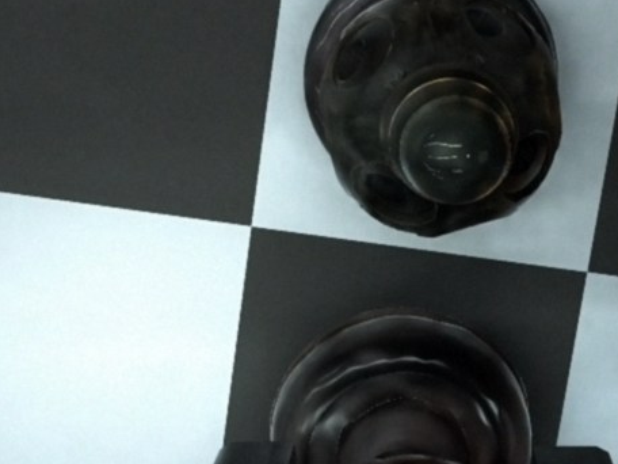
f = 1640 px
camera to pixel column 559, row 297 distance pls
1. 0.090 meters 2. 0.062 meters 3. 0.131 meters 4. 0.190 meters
4
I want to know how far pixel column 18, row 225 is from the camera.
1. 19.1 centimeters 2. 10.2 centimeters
1
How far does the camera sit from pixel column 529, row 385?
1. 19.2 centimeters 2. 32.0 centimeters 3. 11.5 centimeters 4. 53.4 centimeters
1
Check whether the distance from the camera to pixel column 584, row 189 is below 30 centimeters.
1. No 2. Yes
2
